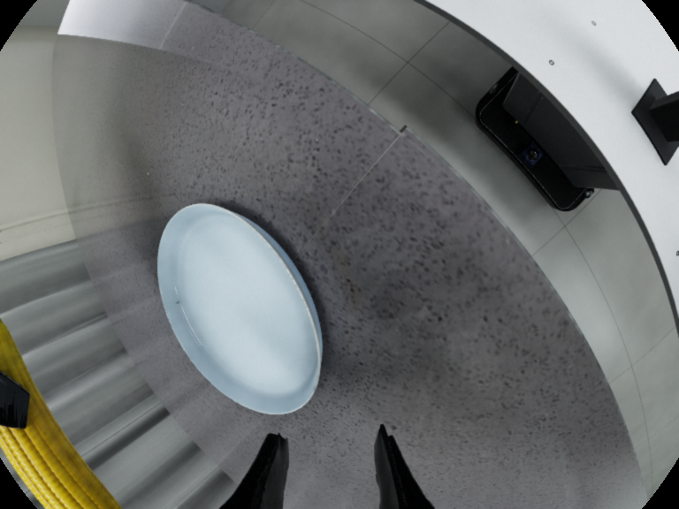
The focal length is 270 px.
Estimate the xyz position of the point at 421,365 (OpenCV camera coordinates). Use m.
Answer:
(0.046, 0.063, 0.141)

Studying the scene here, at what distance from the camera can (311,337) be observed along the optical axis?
0.165 m

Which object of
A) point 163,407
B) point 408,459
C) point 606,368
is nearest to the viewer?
point 408,459

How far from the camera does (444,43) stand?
71.5cm

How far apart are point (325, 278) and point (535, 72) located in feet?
0.775

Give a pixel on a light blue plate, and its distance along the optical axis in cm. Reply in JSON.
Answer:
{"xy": [255, 287], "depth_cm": 17.5}

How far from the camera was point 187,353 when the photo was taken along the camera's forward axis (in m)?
0.218

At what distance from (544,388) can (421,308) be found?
9.2 cm

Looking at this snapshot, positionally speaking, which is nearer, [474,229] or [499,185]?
[474,229]

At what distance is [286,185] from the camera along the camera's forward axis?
0.149 metres

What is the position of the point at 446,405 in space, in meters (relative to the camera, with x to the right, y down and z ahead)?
(0.065, 0.093, 0.141)

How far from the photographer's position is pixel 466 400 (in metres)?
0.135

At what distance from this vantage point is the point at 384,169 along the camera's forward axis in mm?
124

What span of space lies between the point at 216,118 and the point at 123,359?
528 mm

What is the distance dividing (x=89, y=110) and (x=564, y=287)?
1384mm

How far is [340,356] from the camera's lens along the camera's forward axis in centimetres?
16.4

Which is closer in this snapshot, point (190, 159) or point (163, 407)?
point (190, 159)

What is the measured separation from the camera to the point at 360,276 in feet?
0.471
